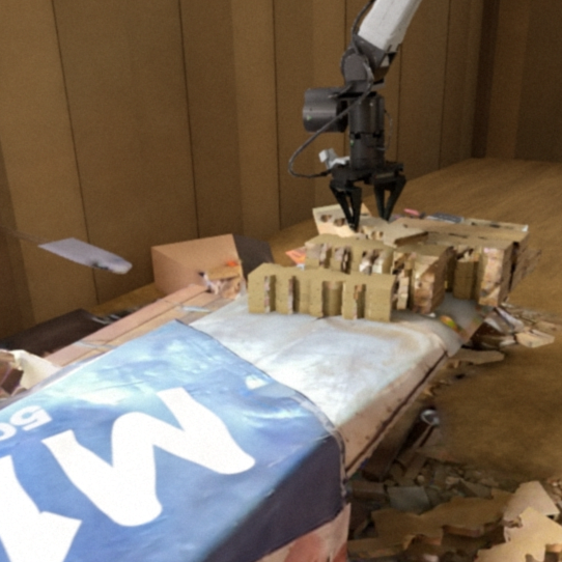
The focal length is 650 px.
Q1. In this picture, how far from the camera is the notched wooden block near (380, 248) (feet)?
A1. 4 feet

Q2. In this picture, how far from the camera is point (215, 35) (feet)?
A2. 6 feet

Q3. In this picture, how far from the camera is point (415, 106) (feet)?
A3. 9 feet

Q4. In this picture, how far from the camera is point (342, 149) (feet)?
A4. 8 feet

Q5. In this picture, how far from the camera is point (202, 123) (feet)?
A5. 6 feet

Q6. In this picture, how far from the camera is point (380, 79) (feet)?
A6. 3 feet

